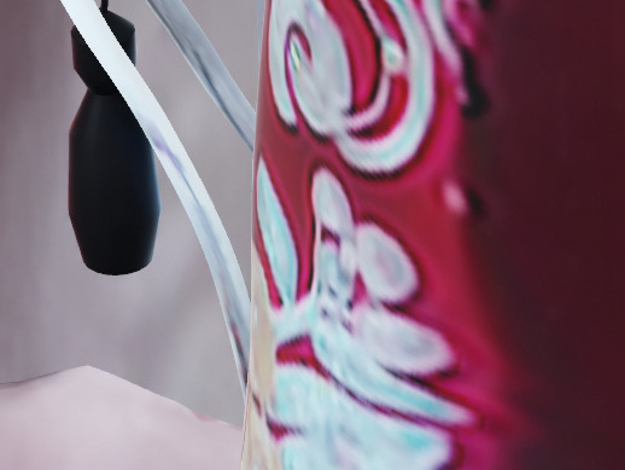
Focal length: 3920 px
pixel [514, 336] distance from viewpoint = 15.4 in.
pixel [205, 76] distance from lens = 31.1 in.
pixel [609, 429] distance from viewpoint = 15.5 in.
